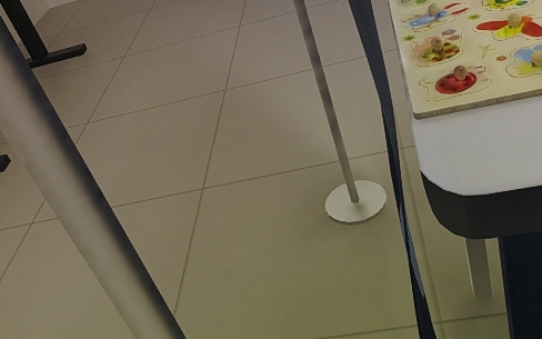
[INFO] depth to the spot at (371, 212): 151.3 cm.
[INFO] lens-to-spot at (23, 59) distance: 22.4 cm.
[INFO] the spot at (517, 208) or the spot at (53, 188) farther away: The spot at (517, 208).
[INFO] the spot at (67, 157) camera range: 24.3 cm.
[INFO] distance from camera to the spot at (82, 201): 25.3 cm.
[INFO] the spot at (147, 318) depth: 29.4 cm.
